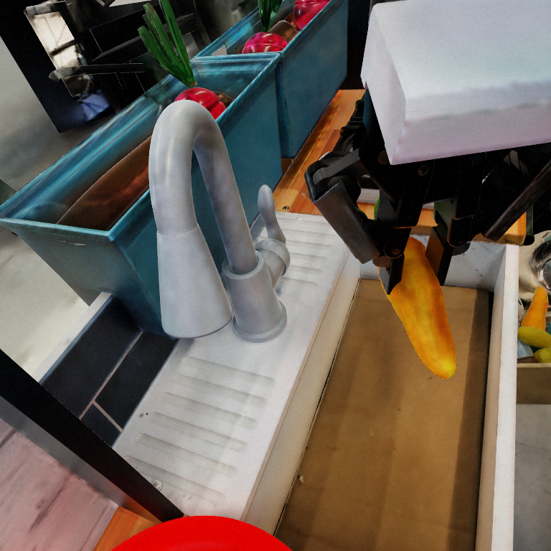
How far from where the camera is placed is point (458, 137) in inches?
4.04

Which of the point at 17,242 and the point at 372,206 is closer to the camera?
the point at 372,206

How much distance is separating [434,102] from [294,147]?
400mm

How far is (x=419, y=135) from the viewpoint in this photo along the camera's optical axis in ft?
0.327

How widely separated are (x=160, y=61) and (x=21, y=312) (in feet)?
4.078

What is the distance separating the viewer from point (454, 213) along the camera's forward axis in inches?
9.02

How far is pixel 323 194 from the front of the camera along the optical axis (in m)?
0.208

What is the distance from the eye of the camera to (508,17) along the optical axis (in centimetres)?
10.2

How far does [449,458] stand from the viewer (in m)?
0.356

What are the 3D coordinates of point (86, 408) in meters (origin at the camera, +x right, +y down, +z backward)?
(-0.132, 0.093, -0.292)

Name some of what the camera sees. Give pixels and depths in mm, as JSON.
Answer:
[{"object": "faucet handle", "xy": [262, 203], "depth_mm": 346}, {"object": "red radish", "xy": [170, 62], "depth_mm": 347}, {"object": "toy carrot", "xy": [419, 312], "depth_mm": 255}, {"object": "grey faucet spout", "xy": [188, 298], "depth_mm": 206}]

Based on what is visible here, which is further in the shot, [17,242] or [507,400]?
[17,242]

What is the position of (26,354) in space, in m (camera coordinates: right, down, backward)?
(-0.707, 0.225, -1.191)

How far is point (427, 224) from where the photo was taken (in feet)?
1.434

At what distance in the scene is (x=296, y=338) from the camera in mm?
365

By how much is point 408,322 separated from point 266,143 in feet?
0.765

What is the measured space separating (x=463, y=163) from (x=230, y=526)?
0.243 m

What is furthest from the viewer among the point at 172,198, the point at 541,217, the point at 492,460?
the point at 541,217
